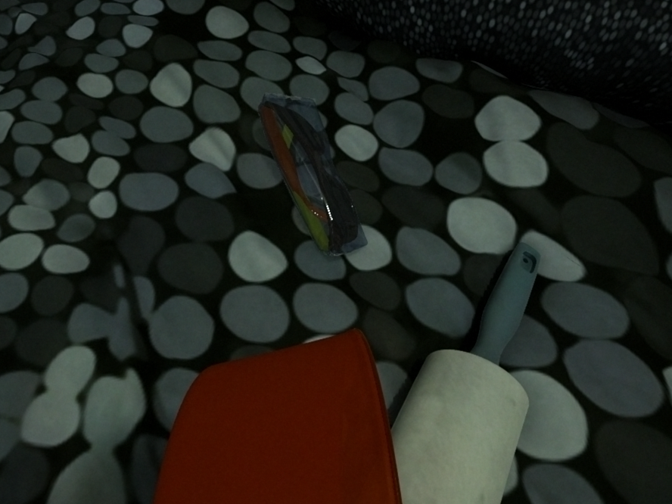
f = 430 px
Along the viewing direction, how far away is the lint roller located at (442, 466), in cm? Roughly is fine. About 21 centimetres
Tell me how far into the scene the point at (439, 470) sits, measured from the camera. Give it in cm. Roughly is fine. About 21 centimetres
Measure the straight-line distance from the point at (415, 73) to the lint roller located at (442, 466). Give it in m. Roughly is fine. About 0.38 metres
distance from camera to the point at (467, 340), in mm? About 318 millimetres
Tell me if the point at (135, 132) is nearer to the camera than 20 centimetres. No
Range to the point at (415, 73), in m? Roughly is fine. About 0.46 metres
